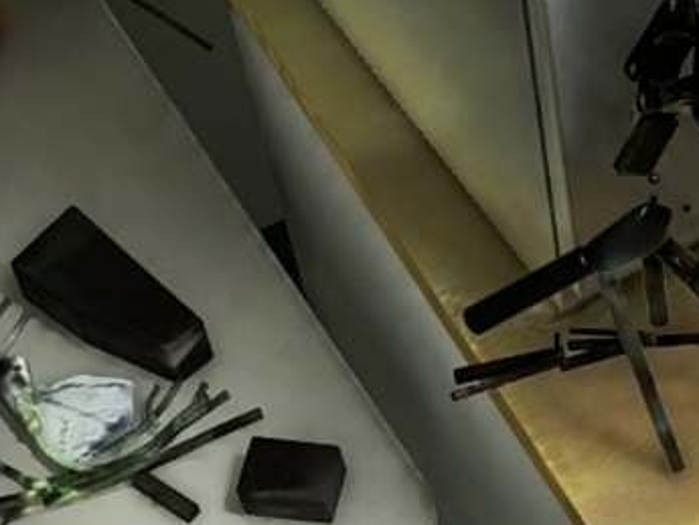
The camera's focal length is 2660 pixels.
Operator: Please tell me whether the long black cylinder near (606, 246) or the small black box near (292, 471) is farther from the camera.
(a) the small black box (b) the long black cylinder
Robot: a
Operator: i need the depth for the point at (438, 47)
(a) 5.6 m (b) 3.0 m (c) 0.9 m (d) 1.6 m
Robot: d
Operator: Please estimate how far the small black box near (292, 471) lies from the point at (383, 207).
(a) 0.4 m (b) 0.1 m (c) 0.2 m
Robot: c
